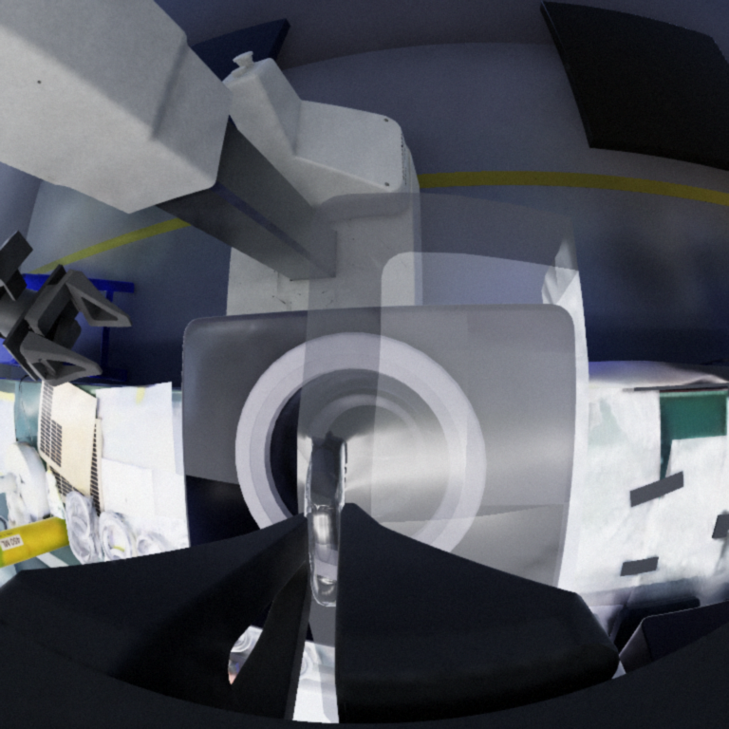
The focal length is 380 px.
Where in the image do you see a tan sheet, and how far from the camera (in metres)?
(65, 455), 0.518 metres

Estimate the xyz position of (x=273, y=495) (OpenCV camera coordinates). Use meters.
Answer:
(-0.032, 0.047, 0.126)

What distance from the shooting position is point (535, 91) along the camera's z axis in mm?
995

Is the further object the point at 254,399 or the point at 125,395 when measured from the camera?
the point at 125,395

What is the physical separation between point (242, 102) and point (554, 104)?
107.1 centimetres

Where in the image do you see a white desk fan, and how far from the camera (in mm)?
(30, 486), 509 mm

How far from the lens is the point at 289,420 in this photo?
0.457 feet

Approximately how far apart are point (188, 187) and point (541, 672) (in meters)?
0.48

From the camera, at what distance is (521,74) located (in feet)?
3.30

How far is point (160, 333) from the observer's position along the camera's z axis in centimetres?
132.5

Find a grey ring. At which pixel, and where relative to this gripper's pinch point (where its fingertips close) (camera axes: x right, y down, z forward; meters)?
[257,486], offset (-0.028, 0.000, 0.032)

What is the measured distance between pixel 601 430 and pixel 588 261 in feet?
2.77

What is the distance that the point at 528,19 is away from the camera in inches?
39.10

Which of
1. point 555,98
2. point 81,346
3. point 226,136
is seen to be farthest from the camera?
point 81,346

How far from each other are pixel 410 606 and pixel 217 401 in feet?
0.40

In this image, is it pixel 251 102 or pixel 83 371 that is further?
pixel 251 102

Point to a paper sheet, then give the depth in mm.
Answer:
(131, 479), 473 mm

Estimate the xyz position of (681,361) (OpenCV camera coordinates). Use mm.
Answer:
(964, -10, 868)

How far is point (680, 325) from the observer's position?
0.87 meters

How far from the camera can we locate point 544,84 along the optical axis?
986 mm

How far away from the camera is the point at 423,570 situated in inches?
1.31
